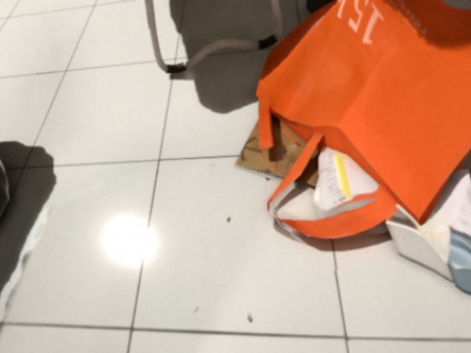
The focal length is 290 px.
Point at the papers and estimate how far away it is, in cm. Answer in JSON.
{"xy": [410, 243], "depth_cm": 41.3}
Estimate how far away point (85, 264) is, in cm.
49.2
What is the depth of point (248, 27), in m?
0.746
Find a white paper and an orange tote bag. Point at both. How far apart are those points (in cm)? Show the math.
White paper: pixel (334, 186), depth ≈ 45.9 cm
Orange tote bag: pixel (400, 84), depth ≈ 43.5 cm
Difference across the image ≈ 17.7 cm
Depth difference = 45.9 - 43.5 = 2.4 cm
Straight-line distance = √(difference across the image² + depth difference²) = √(17.7² + 2.4²) = 17.9 cm
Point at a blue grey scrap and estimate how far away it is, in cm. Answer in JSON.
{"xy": [468, 277], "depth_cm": 38.5}
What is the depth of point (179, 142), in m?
0.592
